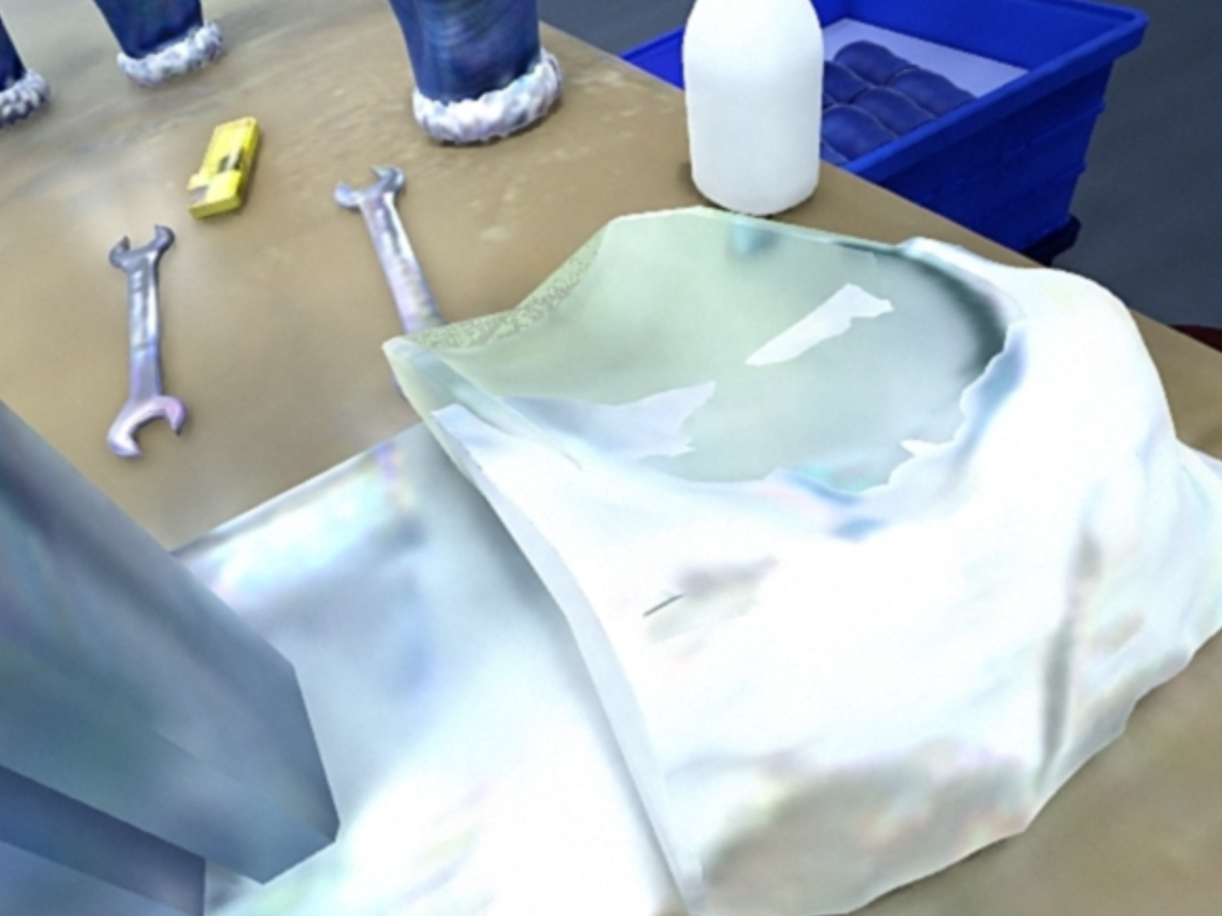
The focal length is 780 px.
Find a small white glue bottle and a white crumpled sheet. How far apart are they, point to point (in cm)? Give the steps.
Small white glue bottle: at (736, 80), depth ≈ 24.6 cm
White crumpled sheet: at (778, 690), depth ≈ 10.9 cm
Difference in the image plane ≈ 15.4 cm
Depth difference = 24.6 − 10.9 = 13.7 cm
Total distance = √(difference in the image plane² + depth difference²) = √(15.4² + 13.7²) = 20.6 cm
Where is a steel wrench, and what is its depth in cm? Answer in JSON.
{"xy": [143, 403], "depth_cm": 27.9}
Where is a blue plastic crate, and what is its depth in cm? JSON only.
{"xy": [1017, 154], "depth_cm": 93.9}
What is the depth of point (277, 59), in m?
0.522
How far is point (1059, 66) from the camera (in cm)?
85.9
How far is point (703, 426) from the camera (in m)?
0.159
